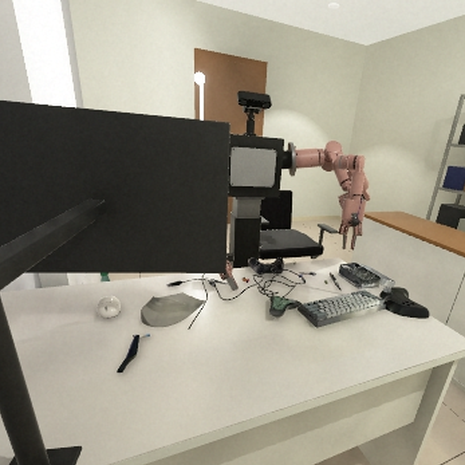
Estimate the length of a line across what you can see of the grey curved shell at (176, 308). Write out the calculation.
Physical span ~ 18.0 cm
Endpoints: (140, 314), (200, 305)
Span in the image = sqrt((200 - 140)**2 + (314 - 305)**2) = 61 px
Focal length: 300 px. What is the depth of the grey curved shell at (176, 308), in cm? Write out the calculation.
Distance from the camera = focal length * physical span / span in the image = 300 * 18.0 / 61 = 88.5 cm
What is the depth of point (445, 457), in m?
1.38
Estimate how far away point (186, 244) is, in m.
0.77
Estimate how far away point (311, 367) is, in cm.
75.3
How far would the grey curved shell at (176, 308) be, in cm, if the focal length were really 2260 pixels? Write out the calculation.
Distance from the camera = focal length * physical span / span in the image = 2260 * 18.0 / 61 = 666.9 cm
